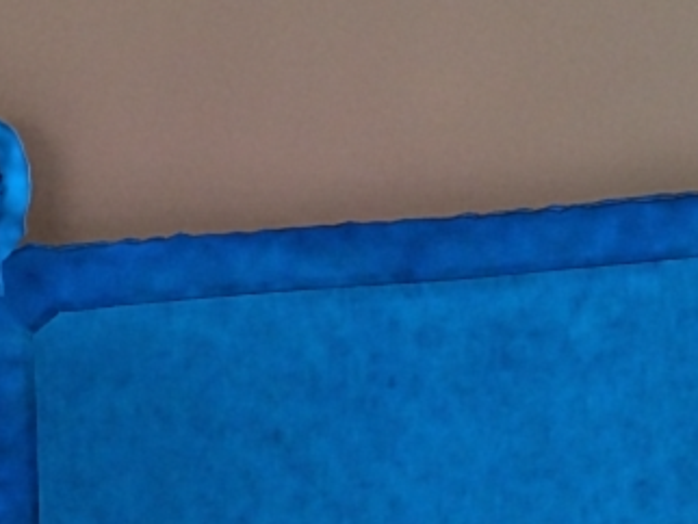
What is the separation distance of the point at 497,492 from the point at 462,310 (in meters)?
0.018

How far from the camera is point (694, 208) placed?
178 millimetres

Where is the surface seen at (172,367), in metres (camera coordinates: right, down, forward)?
(-0.017, 0.010, 0.171)

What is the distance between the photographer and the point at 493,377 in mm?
177

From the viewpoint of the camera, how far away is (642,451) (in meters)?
0.179

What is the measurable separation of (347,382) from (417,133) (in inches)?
1.01

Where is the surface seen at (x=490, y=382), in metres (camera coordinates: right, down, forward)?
(0.014, 0.012, 0.177)

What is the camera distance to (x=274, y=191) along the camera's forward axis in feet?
0.584

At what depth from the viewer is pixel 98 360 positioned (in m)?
0.171

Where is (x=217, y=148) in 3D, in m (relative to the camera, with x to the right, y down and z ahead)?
(-0.013, -0.011, 0.177)

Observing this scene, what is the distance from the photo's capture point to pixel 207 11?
17.7 cm

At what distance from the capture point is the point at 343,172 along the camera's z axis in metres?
0.179

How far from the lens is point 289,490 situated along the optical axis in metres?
0.174

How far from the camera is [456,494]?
0.177 m
